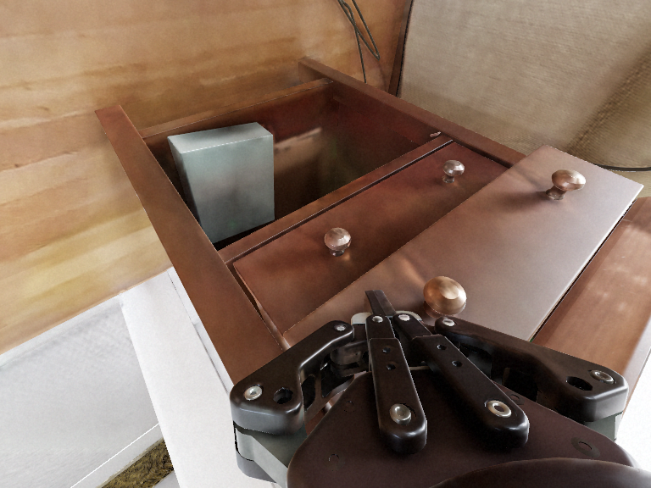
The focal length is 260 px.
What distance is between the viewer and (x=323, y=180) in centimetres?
71.1

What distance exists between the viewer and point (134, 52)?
16.69 inches

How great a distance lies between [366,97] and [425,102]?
0.354m

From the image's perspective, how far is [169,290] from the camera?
0.702 m

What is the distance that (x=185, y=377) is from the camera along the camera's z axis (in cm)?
56.8

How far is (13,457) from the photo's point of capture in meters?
0.804

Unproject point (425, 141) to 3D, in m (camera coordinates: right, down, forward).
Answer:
(0.169, -0.172, 0.434)

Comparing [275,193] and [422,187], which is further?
[275,193]

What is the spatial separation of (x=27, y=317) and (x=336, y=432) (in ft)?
2.775

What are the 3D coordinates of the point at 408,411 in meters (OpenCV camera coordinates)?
(0.021, 0.042, 0.065)

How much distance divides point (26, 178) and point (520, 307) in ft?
2.312

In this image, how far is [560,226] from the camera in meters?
0.223

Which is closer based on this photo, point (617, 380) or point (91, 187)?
point (617, 380)

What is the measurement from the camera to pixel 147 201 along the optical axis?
293 millimetres

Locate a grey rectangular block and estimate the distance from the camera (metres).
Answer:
(214,180), 0.438 metres

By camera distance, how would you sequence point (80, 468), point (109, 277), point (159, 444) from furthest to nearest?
point (159, 444)
point (80, 468)
point (109, 277)

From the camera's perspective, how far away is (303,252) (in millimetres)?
256

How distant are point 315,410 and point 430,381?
4.6cm
